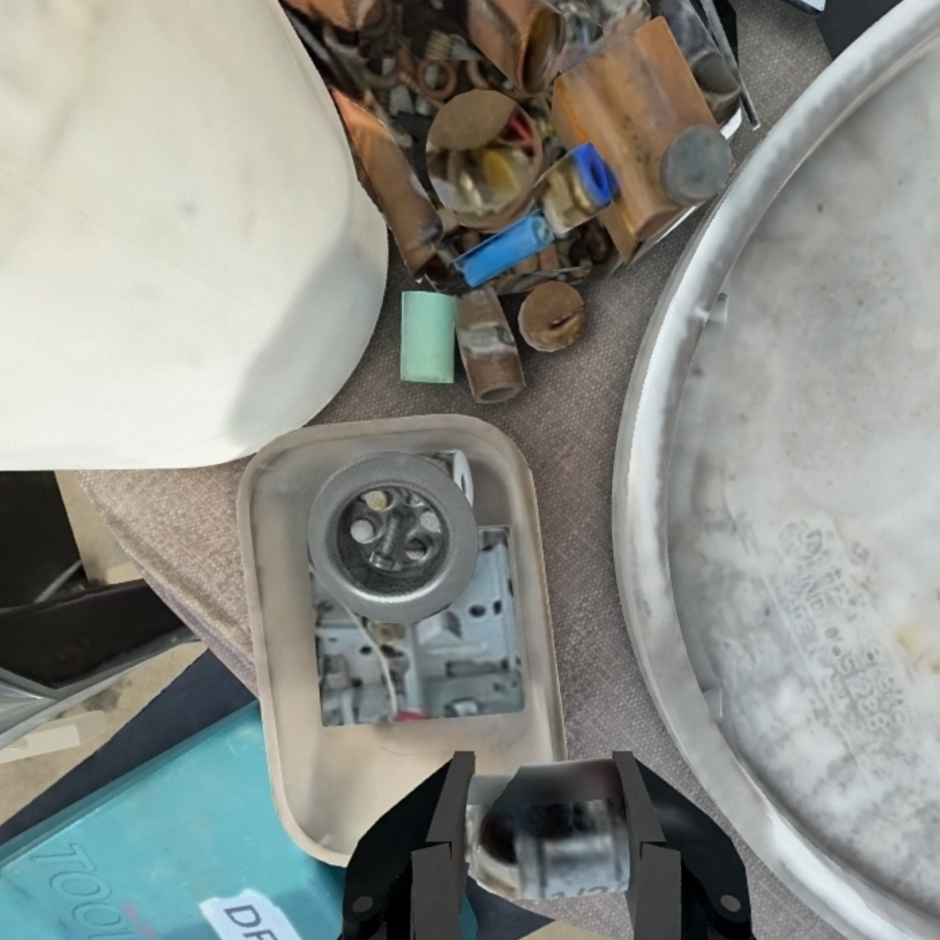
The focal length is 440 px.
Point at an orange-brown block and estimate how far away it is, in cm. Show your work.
Position in the image: (670, 136)
Endpoints: (603, 161), (708, 107)
Span in pixels = √((708 − 603)² + (161 − 107)²) = 118 px
Actual span ≈ 4.3 cm
Distance = focal length × actual span ÷ span in pixels = 440 × 4.3 ÷ 118 = 16.0 cm
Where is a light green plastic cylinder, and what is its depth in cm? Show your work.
Position in the image: (433, 364)
Endpoints: (426, 381), (428, 292)
Span in pixels = √((428 − 426)² + (381 − 292)²) = 89 px
Actual span ≈ 3.4 cm
Distance = focal length × actual span ÷ span in pixels = 440 × 3.4 ÷ 89 = 16.8 cm
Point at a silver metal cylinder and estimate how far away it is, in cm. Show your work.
Position in the image: (536, 844)
Endpoints: (464, 837), (627, 823)
Span in pixels = √((627 − 464)² + (837 − 823)²) = 164 px
Actual span ≈ 4.3 cm
Distance = focal length × actual span ÷ span in pixels = 440 × 4.3 ÷ 164 = 11.5 cm
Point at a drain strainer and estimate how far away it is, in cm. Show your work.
Position in the image: (375, 549)
Endpoints: (393, 451), (393, 623)
Span in pixels = 623 − 451 = 172 px
Actual span ≈ 6.5 cm
Distance = focal length × actual span ÷ span in pixels = 440 × 6.5 ÷ 172 = 16.6 cm
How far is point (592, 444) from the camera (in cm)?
20.1
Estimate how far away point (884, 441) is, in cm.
18.4
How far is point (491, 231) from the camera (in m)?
0.17
